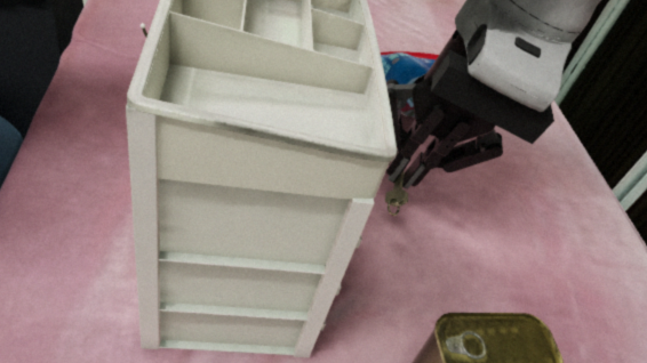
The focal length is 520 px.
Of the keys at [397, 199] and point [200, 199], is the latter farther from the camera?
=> No
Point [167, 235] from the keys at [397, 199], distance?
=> 26.0 centimetres
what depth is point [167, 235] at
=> 32.4 centimetres
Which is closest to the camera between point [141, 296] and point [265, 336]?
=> Point [141, 296]
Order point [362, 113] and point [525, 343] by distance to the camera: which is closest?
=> Point [362, 113]
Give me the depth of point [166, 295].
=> 37.1 centimetres
